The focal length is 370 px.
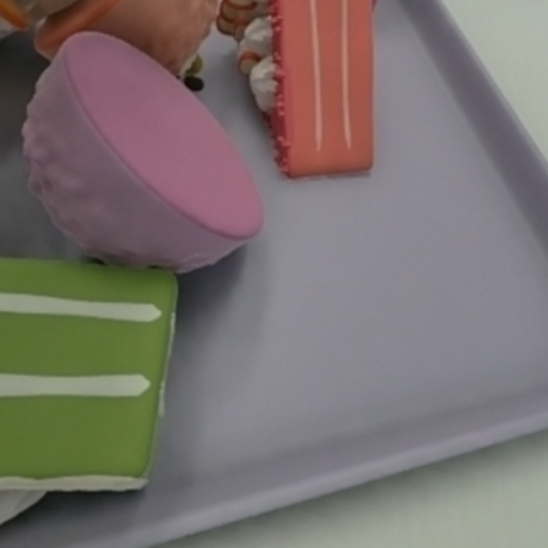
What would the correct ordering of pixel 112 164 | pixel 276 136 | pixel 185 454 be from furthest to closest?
1. pixel 276 136
2. pixel 185 454
3. pixel 112 164

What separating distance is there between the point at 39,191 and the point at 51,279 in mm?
17

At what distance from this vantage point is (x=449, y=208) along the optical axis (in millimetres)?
131

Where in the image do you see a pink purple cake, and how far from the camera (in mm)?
(188, 205), 63 mm

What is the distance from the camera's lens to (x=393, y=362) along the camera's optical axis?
0.109 metres

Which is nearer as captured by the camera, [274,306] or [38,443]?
[38,443]

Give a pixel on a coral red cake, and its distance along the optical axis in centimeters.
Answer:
(300, 54), 10.4 centimeters

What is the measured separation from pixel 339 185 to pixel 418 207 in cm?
2.9

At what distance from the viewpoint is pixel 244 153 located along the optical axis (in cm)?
12.0

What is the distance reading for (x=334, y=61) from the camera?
0.109 m

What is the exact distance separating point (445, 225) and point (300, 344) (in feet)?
0.219

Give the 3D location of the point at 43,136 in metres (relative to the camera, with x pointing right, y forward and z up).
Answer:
(-0.040, 0.060, 0.025)

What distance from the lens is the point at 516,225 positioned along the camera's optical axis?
0.136 metres

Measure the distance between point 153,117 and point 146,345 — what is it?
1.70 inches

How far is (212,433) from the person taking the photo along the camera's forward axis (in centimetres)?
9.3

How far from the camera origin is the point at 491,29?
18.4cm

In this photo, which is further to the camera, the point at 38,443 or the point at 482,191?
the point at 482,191

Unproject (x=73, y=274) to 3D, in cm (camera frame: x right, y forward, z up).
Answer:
(-3.7, 6.9, 0.1)

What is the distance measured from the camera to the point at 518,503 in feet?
0.354
